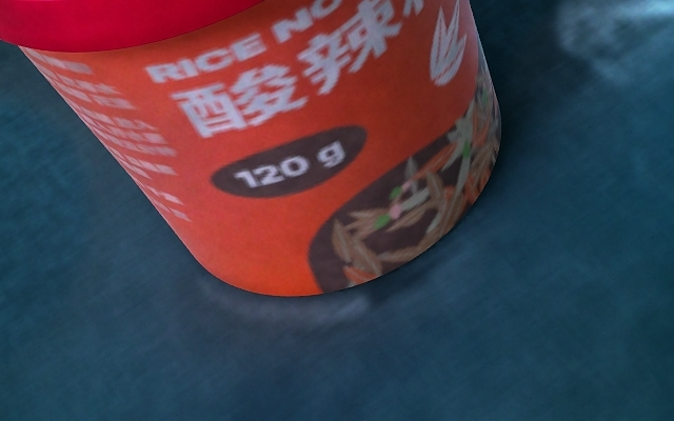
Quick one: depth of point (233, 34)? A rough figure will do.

approximately 35 centimetres

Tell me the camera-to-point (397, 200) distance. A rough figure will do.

approximately 41 centimetres

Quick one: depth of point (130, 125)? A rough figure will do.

approximately 38 centimetres

